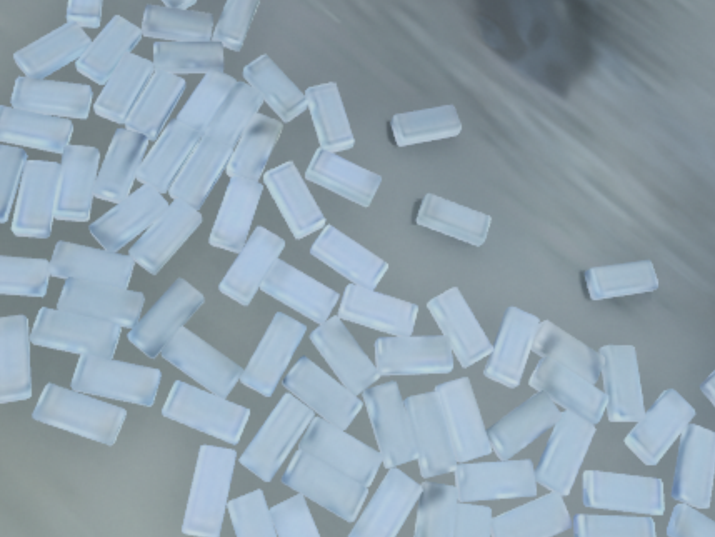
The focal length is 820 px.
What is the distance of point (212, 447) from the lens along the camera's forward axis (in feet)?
0.425

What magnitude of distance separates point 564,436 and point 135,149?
8.6cm

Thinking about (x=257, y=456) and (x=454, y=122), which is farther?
(x=454, y=122)

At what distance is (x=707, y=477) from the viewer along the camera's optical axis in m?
0.142

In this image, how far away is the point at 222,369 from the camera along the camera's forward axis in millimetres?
133

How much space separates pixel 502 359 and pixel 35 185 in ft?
0.271

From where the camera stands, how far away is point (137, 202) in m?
0.137

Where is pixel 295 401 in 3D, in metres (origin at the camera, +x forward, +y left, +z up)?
(0.133, 0.010, -0.020)

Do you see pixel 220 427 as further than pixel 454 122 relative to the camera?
No

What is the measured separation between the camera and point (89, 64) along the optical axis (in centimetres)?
14.2

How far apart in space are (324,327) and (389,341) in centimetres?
1.1

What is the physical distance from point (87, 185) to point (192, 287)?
25 mm

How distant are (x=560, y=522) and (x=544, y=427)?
14 millimetres

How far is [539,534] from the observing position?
13.4 centimetres

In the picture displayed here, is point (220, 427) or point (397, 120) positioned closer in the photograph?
point (220, 427)

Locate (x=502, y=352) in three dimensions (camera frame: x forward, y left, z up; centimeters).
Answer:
(14.1, -2.4, -1.4)

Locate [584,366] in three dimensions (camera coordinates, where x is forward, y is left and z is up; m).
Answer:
(0.143, -0.038, -0.016)

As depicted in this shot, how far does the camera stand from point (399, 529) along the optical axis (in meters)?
0.131

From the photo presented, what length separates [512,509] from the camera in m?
0.137

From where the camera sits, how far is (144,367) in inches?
5.15
